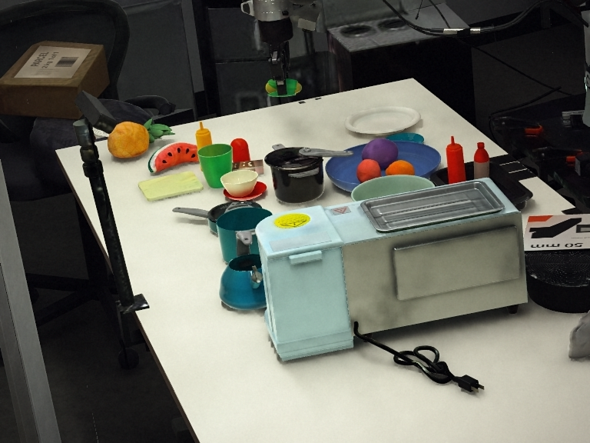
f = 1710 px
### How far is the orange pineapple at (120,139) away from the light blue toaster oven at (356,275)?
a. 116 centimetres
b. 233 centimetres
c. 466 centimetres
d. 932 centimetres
a

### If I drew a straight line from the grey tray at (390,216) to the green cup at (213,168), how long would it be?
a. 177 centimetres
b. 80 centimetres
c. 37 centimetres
b

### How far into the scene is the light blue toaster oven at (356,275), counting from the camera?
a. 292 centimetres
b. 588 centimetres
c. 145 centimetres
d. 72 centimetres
a

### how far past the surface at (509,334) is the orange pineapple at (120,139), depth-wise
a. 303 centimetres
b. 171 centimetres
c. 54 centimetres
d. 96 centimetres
d

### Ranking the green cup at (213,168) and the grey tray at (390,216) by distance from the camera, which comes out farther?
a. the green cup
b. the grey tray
a

